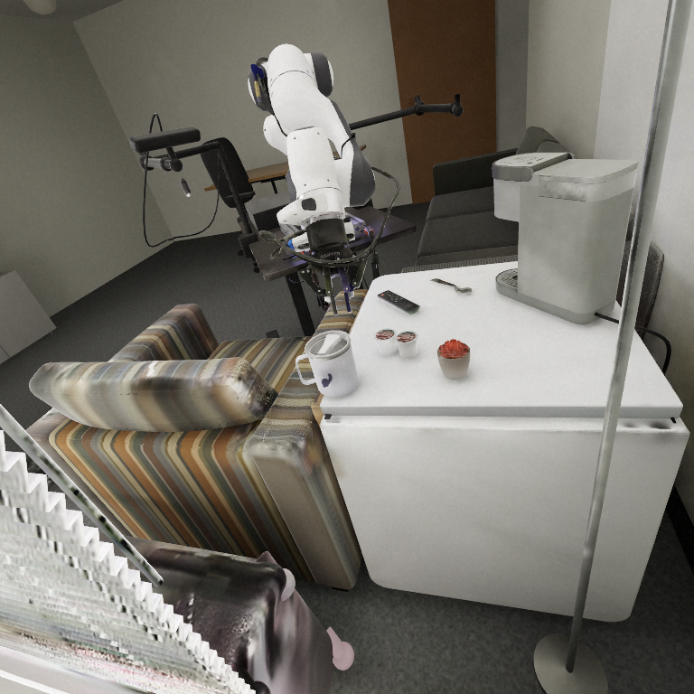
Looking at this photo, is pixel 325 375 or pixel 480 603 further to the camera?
pixel 480 603

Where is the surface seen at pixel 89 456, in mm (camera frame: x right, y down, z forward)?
(-666, 283, 1003)

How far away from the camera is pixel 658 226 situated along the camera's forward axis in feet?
3.69

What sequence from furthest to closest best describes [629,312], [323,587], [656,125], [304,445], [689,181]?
[323,587], [689,181], [304,445], [629,312], [656,125]

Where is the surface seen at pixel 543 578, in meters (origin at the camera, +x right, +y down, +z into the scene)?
(0.438, 0.516, 0.865)

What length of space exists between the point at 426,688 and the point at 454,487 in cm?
53.6

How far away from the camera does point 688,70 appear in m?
0.94

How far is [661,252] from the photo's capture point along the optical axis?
109.5 cm

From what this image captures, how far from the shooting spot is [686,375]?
0.99 m

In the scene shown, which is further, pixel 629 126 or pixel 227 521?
pixel 629 126

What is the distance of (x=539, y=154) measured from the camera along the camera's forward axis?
0.82 m

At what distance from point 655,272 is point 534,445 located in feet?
2.66

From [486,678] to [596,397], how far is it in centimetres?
73.7

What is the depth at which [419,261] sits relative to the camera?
1895mm

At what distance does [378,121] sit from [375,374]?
1264mm

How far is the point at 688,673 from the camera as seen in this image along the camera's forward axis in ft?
2.74

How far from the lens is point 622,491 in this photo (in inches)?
26.53
